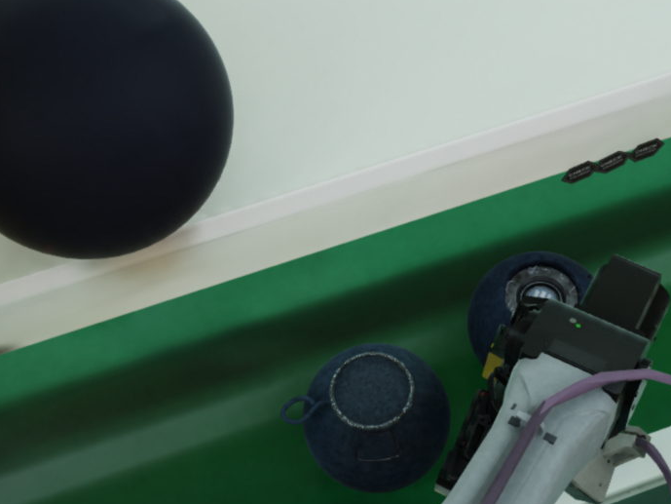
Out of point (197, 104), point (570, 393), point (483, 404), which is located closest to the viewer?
point (197, 104)

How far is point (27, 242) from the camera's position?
1.516 feet

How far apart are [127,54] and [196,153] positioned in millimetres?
50

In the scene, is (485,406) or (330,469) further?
(330,469)

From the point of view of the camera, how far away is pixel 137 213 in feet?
1.472

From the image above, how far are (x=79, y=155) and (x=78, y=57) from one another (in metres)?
0.038

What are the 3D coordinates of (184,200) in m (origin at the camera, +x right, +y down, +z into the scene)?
(-0.064, -0.022, 0.462)

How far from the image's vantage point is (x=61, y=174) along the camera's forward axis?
0.428m

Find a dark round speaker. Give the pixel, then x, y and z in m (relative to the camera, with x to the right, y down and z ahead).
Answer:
(124, 76), at (-0.082, -0.068, 0.427)

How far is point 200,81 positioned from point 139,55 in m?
0.029

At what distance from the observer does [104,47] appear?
0.426 metres

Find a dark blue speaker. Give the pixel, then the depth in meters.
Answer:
[361,391], 0.911 meters

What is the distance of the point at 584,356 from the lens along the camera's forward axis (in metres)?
0.637

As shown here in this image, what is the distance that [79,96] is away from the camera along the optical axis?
0.421m

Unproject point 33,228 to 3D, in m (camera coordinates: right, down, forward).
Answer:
(-0.123, -0.010, 0.448)

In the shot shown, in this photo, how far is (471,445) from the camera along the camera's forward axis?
2.617 feet

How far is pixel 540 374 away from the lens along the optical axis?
2.054 ft

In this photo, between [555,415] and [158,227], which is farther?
[555,415]
